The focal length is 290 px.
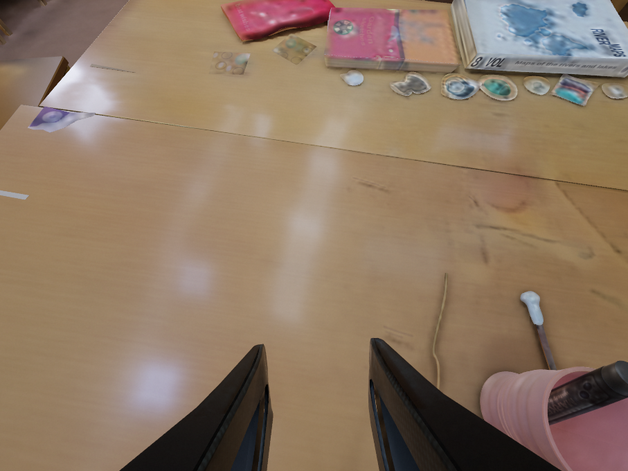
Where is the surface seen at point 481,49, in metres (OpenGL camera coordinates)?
(0.282, 0.311, -0.466)

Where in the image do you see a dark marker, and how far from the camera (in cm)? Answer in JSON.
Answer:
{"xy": [564, 397], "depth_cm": 20.8}

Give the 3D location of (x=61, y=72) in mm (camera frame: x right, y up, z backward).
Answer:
(-798, 516, -924)

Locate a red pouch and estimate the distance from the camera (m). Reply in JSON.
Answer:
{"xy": [298, 10], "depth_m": 0.565}

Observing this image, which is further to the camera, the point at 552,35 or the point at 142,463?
the point at 552,35

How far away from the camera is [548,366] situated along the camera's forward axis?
0.285m

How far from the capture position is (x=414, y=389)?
0.207 feet

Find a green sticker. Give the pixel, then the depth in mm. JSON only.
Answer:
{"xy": [499, 86], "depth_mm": 474}

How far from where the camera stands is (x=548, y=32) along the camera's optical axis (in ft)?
1.588

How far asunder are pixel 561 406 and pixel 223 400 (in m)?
0.271

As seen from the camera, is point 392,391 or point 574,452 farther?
point 574,452

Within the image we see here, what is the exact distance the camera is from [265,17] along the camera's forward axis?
0.557m

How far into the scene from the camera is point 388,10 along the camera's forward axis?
0.543 m

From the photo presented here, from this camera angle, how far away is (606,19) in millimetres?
498

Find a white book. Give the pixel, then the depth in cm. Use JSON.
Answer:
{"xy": [512, 42], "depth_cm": 47.2}

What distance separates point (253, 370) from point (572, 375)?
0.891 ft

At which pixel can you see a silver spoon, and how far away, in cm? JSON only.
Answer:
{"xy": [538, 316], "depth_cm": 30.4}

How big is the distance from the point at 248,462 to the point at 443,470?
54mm

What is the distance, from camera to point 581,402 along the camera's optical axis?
197 millimetres

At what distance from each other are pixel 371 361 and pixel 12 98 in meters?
1.260

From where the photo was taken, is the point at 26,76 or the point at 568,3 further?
the point at 26,76

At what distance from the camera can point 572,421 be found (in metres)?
0.243
